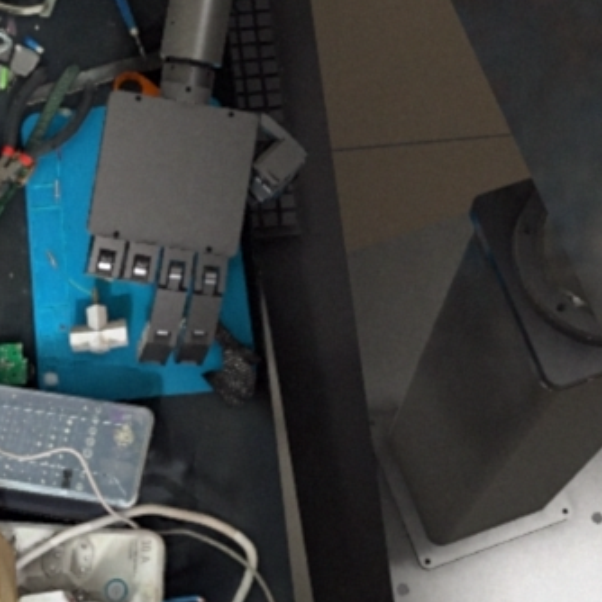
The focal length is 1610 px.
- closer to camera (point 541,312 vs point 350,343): point 541,312
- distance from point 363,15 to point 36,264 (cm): 108
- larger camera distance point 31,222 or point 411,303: point 411,303
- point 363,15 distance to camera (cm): 244
